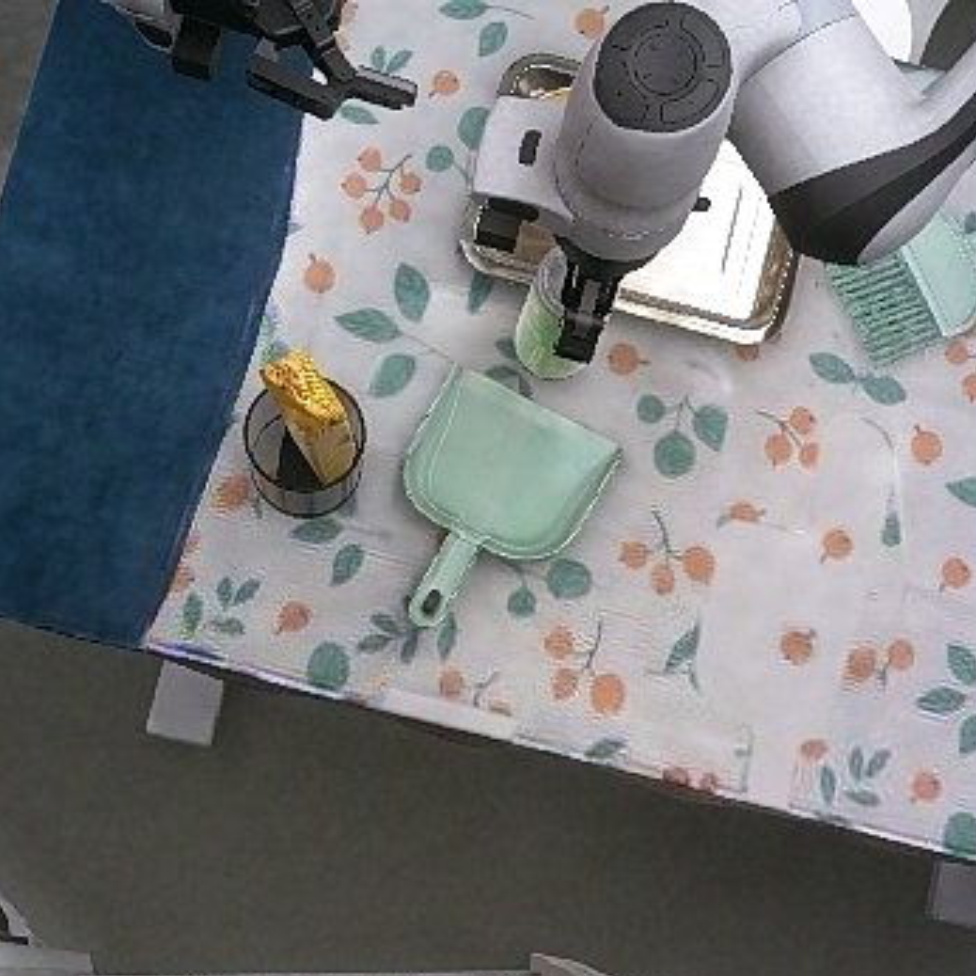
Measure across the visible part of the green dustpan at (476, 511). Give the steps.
Real size ≈ 12.3 cm
Endpoints: (403, 471), (552, 554)
Apparent size = √((552 - 403)² + (554 - 471)²) = 171 px
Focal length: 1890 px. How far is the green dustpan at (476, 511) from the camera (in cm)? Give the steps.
Depth = focal length · real size / apparent size = 1890 · 12.3 / 171 = 135.9 cm
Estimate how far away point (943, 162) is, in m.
0.988
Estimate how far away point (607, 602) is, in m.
1.382
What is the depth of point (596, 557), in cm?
138.8
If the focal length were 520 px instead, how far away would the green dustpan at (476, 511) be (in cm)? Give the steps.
Depth = focal length · real size / apparent size = 520 · 12.3 / 171 = 37.4 cm
